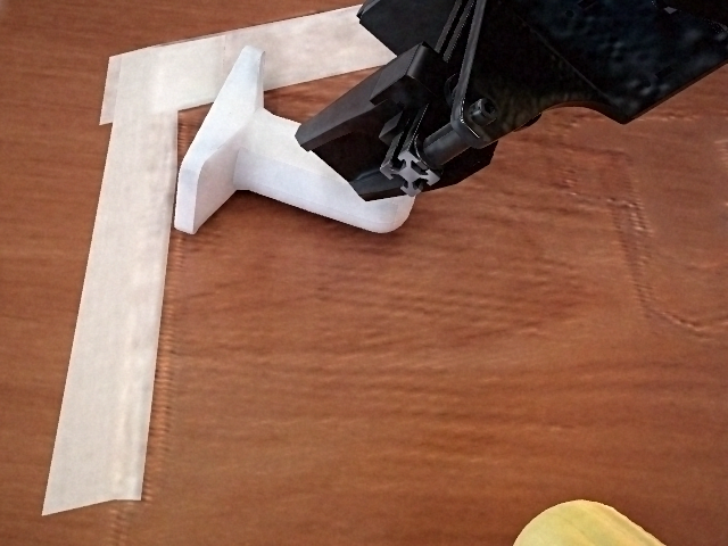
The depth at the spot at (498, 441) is 589 mm.
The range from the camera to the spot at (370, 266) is 622 mm.
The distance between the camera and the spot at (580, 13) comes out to 540 mm.
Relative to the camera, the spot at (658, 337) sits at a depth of 612 mm.
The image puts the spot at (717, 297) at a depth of 621 mm.
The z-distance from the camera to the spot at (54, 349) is 600 mm.
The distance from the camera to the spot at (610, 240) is 632 mm.
